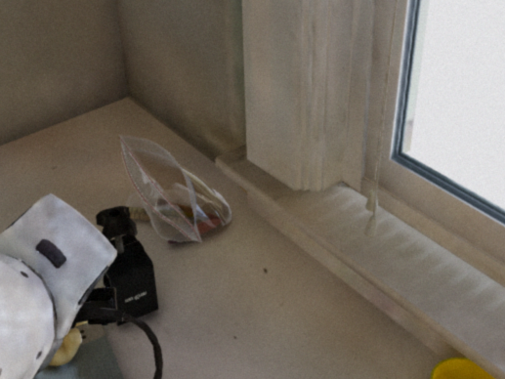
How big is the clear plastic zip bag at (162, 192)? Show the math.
Real size ≈ 14.2 cm
Edge pixels: (123, 162), (218, 235)
Apparent size = √((218 - 123)² + (235 - 162)²) = 120 px
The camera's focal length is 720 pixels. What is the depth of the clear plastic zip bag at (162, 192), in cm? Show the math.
Depth = focal length × real size / apparent size = 720 × 14.2 / 120 = 85.2 cm
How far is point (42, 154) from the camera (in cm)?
101.9
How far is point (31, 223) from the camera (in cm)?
46.8
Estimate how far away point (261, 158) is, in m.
0.825
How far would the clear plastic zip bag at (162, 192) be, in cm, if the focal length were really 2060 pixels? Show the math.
Depth = focal length × real size / apparent size = 2060 × 14.2 / 120 = 243.8 cm
